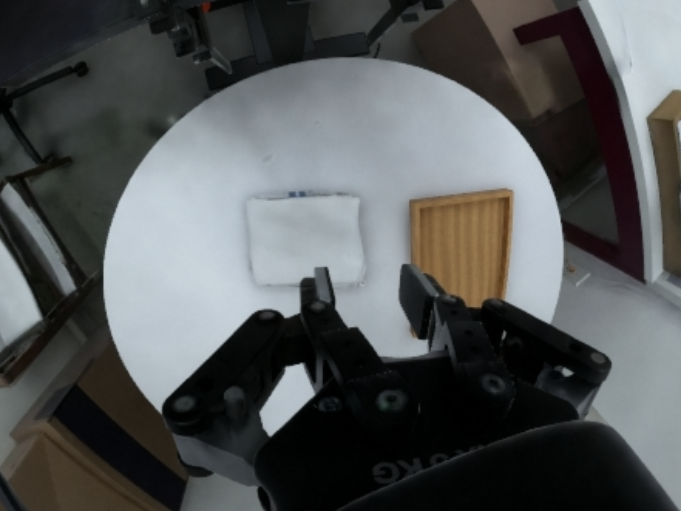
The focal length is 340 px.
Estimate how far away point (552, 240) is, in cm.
52.5
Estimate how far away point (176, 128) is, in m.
0.476
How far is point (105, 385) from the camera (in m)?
0.925
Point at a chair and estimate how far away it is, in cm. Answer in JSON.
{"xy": [51, 283], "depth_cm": 89.0}
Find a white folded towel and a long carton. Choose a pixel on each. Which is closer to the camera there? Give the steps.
White folded towel: at (272, 221), depth ≈ 49.5 cm
Long carton: at (666, 111), depth ≈ 39.5 cm
Compare the depths: 39.5 < 49.5
Closer: long carton
